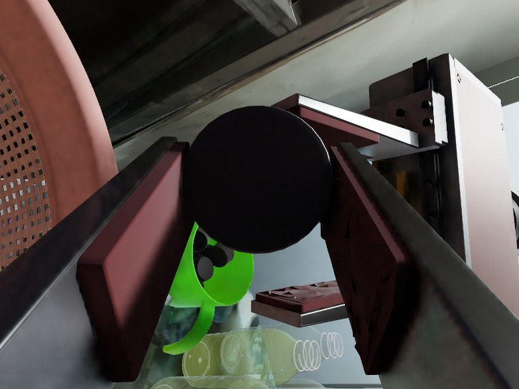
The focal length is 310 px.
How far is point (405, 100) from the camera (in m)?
0.14
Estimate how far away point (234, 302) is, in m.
0.39
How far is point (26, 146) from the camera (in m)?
0.16
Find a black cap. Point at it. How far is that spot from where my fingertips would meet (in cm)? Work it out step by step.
Where the fingertips would meet: pixel (257, 183), depth ~ 7.7 cm
Black cap: pixel (248, 175), depth ~ 6.4 cm
Ahead = object depth - fingertip depth = 6.4 - 7.7 = -1.3 cm
Right of the fingertips ~ -0.1 cm
Down from the fingertips ~ -0.2 cm
Straight-line distance = sqrt(ahead**2 + right**2 + down**2) = sqrt((-1.3)**2 + (-0.1)**2 + (-0.2)**2) = 1.3 cm
